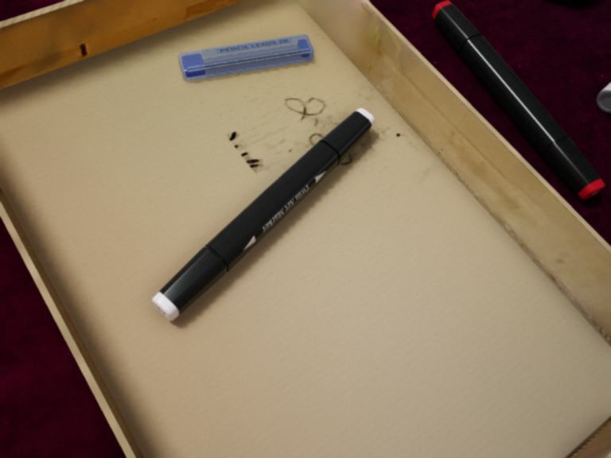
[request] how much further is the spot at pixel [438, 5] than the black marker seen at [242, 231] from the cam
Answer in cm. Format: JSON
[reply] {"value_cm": 9.0}
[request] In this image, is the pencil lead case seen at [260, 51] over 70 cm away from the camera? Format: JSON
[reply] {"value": false}
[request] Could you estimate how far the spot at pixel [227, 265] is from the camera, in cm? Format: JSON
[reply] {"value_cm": 25.6}
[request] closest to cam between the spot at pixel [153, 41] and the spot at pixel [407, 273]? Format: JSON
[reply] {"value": "spot at pixel [407, 273]"}
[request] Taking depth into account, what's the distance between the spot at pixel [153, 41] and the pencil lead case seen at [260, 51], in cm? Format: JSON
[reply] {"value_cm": 6.2}
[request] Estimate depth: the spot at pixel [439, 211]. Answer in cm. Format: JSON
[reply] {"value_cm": 29.4}
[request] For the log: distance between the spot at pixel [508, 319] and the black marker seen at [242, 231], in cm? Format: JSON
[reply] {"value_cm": 13.3}
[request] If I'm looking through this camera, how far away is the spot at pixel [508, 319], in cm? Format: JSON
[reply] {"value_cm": 27.2}
